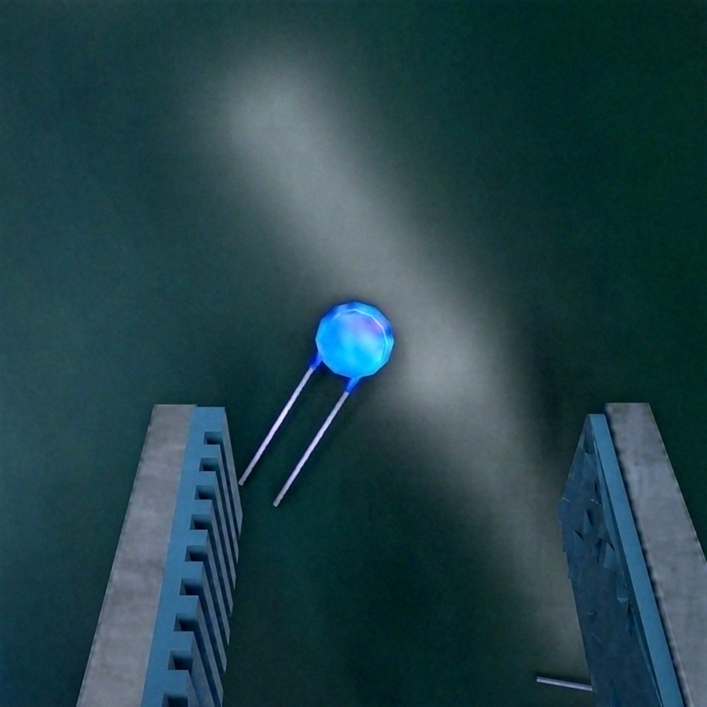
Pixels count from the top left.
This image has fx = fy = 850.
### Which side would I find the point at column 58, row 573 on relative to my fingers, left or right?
left

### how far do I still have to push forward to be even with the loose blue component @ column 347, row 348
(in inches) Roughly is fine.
1

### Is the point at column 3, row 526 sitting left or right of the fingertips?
left

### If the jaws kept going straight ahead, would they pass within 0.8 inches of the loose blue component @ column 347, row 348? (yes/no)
yes

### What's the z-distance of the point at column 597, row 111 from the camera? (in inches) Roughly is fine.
5

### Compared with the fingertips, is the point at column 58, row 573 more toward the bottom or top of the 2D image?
bottom

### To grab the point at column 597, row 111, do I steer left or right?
right

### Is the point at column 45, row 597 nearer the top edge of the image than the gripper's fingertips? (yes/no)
no

